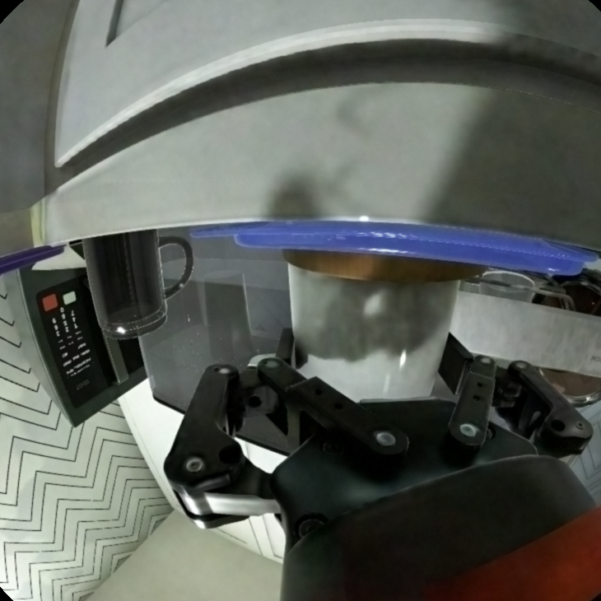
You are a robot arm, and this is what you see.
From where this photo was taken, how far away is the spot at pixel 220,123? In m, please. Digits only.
0.072

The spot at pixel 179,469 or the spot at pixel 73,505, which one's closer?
spot at pixel 179,469

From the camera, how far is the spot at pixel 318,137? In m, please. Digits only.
0.063

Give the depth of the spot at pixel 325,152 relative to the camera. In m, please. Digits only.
0.064

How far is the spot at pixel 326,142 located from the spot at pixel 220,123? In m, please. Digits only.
0.035

